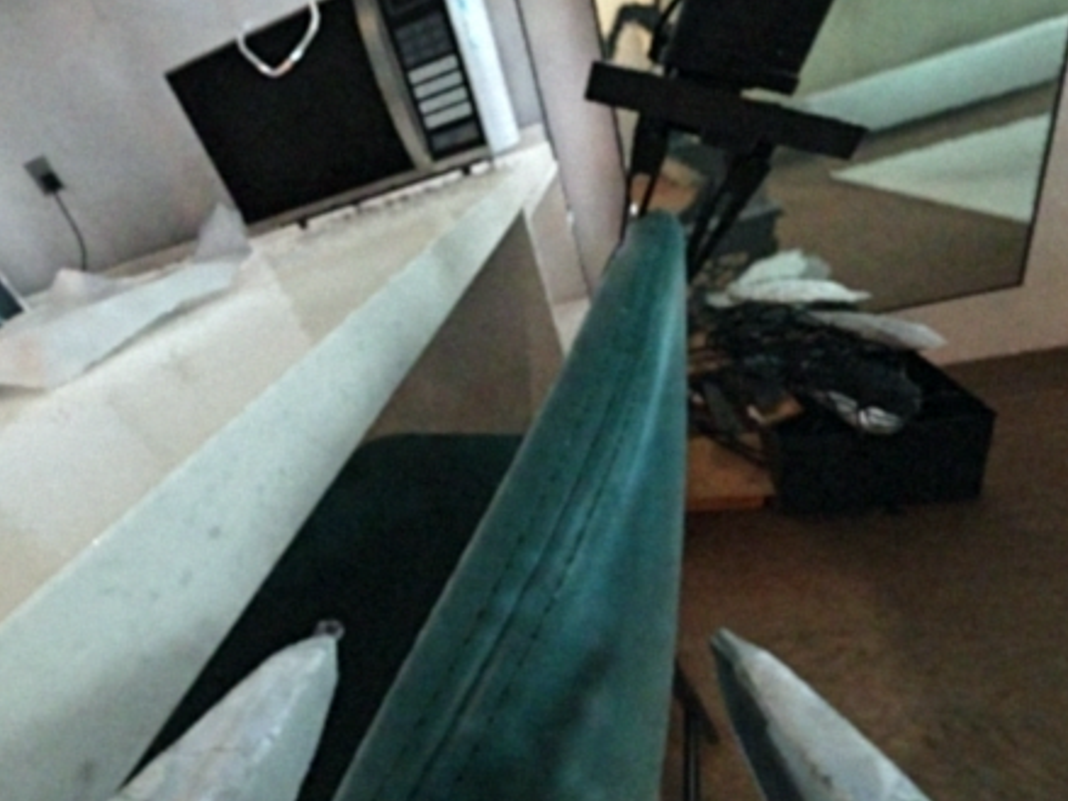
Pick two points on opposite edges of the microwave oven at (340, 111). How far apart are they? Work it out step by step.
Physical size ≈ 54.9 cm
Edges: (216, 170), (493, 39)
Size in pixels = sqrt((493 - 216)^2 + (170 - 39)^2) = 306 px
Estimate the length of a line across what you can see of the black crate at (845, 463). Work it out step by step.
Physical size ≈ 47.7 cm
Edges: (841, 287), (841, 511)
Size in pixels = 511 - 287 = 224 px
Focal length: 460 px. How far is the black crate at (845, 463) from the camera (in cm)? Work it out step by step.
Depth = focal length * physical size / size in pixels = 460 * 47.7 / 224 = 98.0 cm
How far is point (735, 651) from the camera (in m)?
0.080
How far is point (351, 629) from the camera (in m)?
0.327
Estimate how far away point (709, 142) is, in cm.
19.9
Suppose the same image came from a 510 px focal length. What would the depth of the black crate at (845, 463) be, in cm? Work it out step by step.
Depth = focal length * physical size / size in pixels = 510 * 47.7 / 224 = 108.6 cm
